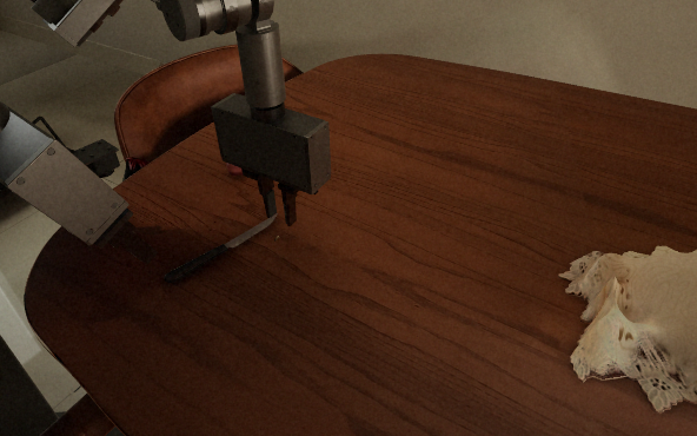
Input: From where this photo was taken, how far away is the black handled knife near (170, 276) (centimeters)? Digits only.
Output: 69.8
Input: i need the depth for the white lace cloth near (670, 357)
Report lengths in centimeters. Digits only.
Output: 57.8
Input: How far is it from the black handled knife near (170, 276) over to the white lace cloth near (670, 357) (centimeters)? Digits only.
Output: 60.8
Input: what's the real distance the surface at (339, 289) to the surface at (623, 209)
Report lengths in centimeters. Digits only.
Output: 45.7
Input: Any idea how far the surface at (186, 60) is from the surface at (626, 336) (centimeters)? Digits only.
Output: 100.5
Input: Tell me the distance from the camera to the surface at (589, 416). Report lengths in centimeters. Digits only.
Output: 54.3
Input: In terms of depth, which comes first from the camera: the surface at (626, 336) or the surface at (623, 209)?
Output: surface at (626, 336)
